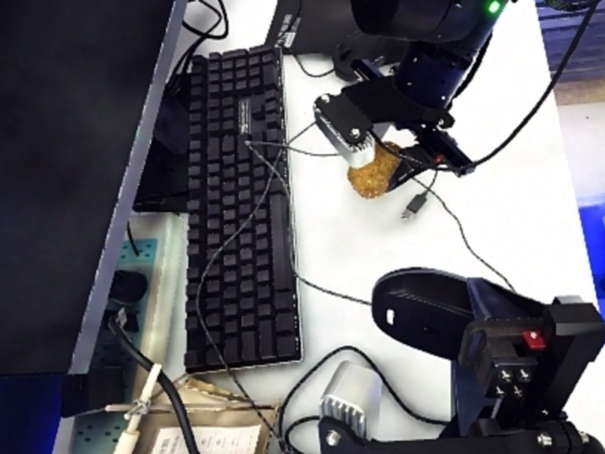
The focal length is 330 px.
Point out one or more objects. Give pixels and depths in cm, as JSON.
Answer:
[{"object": "black keyboard", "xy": [230, 107], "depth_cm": 47.4}]

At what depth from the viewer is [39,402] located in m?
0.417

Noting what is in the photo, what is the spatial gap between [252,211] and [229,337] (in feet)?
0.480

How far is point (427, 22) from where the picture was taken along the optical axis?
22.3cm

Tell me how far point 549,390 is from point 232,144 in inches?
16.36

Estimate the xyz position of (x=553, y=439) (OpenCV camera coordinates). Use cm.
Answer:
(9.4, 8.0, 10.6)

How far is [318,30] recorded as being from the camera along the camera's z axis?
52.9 cm

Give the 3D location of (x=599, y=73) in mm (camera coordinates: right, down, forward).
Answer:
(1048, -539, 1056)

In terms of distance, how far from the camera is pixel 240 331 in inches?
14.49

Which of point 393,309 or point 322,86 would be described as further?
point 322,86

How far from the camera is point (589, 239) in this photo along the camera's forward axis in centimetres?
81.6

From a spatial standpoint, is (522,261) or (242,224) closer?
(522,261)

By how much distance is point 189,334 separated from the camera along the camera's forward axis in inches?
15.34

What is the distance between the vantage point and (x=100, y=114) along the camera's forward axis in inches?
12.43

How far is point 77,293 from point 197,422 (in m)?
0.138

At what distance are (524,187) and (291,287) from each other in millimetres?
293

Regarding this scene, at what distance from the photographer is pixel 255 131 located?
466mm

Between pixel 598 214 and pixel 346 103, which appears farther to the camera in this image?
pixel 598 214
